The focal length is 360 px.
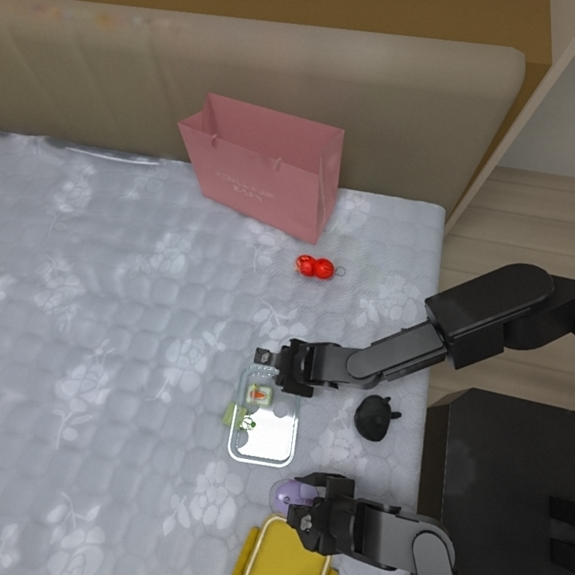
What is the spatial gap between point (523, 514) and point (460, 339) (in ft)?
2.42

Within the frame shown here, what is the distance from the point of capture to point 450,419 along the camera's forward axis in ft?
3.29

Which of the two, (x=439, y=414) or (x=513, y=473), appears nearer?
(x=513, y=473)

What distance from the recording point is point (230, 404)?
2.525ft

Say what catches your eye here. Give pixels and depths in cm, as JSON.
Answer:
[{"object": "green toy keychain", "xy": [260, 392], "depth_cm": 77.2}, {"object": "clear divided lunch box", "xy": [278, 439], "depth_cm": 75.5}, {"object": "black rounded toy", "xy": [370, 409], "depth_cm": 72.6}, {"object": "pink paper shopping bag", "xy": [225, 142], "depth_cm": 73.6}, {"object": "red keychain", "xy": [326, 270], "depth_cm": 85.3}]

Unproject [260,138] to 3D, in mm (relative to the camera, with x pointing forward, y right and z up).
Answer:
(848, -65, 352)

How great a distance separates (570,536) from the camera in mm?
890

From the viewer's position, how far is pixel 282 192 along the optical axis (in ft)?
2.60

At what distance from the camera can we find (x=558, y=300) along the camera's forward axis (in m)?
0.49

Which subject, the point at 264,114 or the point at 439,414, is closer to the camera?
the point at 264,114

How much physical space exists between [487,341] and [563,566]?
73.4 centimetres

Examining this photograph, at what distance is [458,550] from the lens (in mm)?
891

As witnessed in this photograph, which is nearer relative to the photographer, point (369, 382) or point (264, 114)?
point (369, 382)

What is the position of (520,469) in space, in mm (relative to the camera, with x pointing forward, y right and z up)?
(949, 618, -483)

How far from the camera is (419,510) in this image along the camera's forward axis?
108.0 cm

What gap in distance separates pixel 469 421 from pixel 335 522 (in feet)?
2.13

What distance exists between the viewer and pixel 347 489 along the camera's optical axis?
571 millimetres

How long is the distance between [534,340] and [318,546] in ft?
1.46
